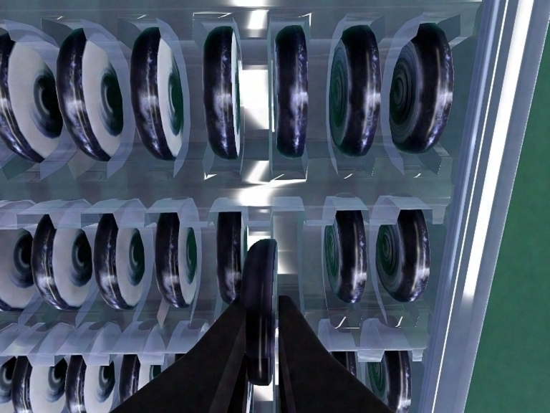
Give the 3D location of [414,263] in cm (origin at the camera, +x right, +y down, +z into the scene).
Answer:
(4.4, 1.8, 12.3)

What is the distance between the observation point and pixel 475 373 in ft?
0.62

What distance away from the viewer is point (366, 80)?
103 mm

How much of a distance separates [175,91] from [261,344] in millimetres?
82

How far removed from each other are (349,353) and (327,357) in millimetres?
83

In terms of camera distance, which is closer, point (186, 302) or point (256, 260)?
point (256, 260)

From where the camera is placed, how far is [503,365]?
188mm

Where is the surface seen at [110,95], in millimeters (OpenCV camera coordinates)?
(-51, -35, 121)

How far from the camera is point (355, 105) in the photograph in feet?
0.35

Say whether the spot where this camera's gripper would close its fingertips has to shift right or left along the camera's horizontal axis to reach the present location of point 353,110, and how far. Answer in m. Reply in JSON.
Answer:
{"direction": "right", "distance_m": 0.025}

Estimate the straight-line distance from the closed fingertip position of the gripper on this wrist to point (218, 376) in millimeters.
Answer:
47

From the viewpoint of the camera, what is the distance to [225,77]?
101 millimetres

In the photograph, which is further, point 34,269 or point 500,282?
point 500,282

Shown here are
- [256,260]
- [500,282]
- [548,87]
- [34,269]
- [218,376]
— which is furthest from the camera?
[500,282]

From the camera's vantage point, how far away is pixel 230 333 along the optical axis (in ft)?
0.25

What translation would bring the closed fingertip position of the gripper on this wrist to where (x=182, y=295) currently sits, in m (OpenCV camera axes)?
(-0.027, -0.001, 0.020)

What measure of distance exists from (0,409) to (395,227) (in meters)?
0.17

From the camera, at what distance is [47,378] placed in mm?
151

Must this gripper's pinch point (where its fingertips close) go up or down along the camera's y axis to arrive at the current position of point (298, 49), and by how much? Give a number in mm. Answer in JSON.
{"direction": "up", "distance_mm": 72}

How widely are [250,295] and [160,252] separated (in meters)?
0.04

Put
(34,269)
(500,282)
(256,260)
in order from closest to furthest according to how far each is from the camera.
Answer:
1. (256,260)
2. (34,269)
3. (500,282)

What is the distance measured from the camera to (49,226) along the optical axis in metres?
0.12

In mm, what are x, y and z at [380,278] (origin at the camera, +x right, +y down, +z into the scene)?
(41, 28, 150)

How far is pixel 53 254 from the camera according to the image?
0.12 m

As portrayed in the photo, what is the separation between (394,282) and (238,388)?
0.07 meters

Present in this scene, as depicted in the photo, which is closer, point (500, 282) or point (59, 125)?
point (59, 125)

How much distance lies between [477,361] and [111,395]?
0.17m
